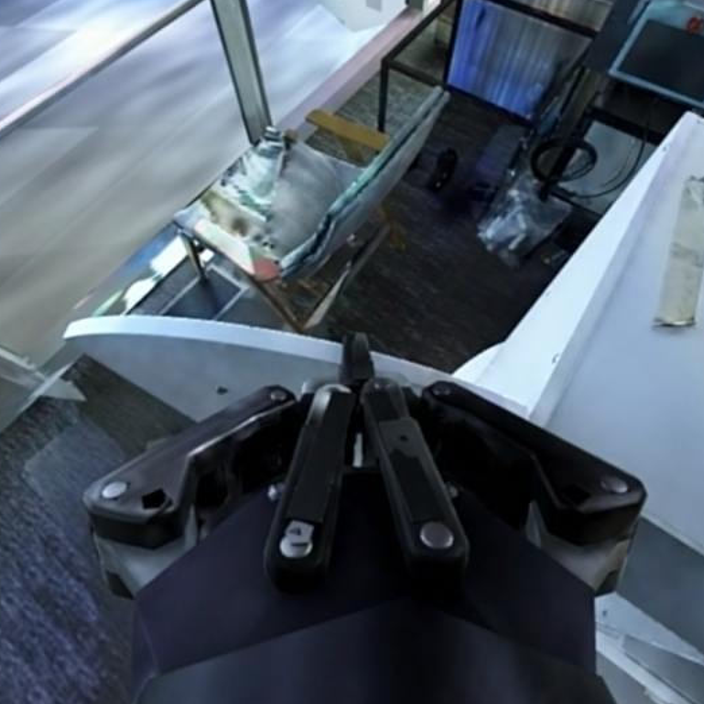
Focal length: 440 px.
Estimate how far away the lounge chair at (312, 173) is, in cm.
189.7
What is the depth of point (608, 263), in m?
0.26
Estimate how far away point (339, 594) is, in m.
0.08
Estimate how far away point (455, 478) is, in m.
0.13
